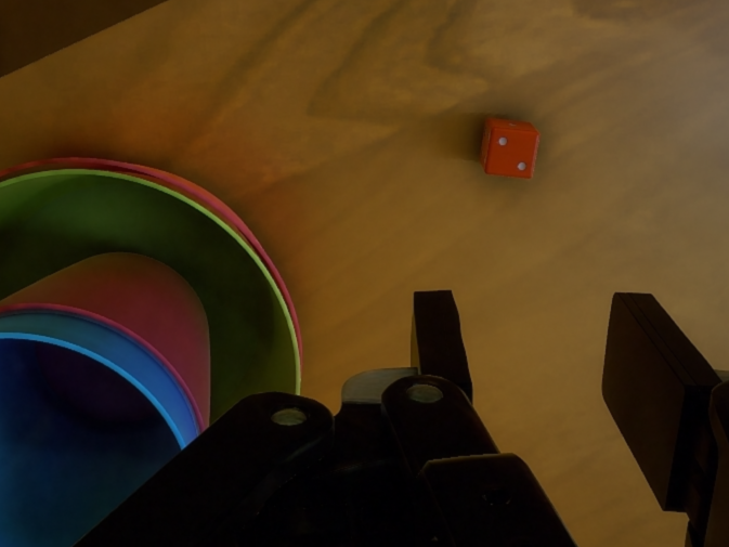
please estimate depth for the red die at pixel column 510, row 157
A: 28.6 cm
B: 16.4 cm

A

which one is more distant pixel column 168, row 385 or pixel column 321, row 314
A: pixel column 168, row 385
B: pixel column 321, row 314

B

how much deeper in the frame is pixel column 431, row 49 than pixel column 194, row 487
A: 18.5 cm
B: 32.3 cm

A

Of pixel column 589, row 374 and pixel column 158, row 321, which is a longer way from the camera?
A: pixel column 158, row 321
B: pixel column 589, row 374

B

